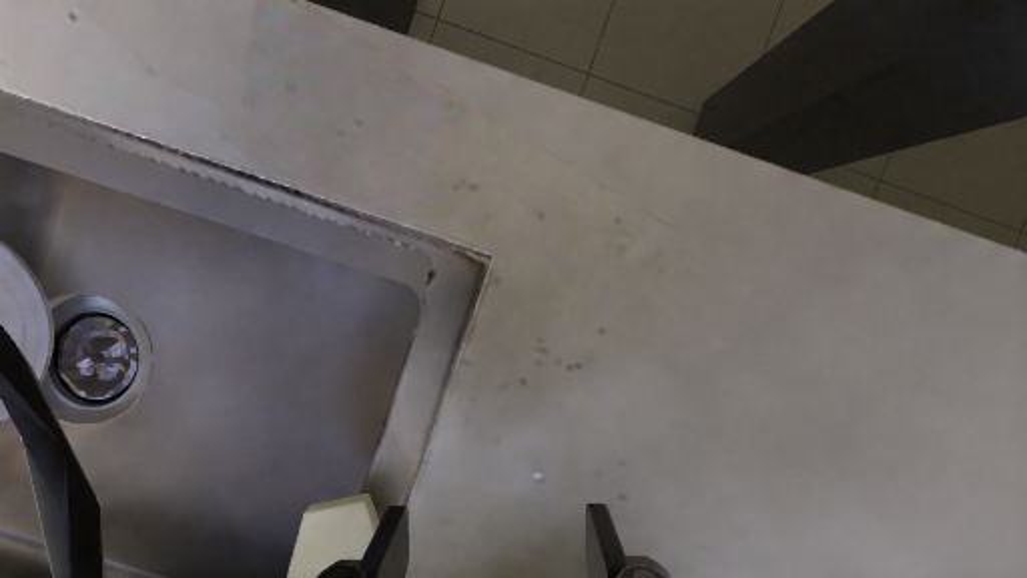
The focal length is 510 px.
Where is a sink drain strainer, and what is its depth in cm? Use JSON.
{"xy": [111, 372], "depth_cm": 44.2}
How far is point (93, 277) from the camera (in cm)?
42.5
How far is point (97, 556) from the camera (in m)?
0.069
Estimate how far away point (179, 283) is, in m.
0.426
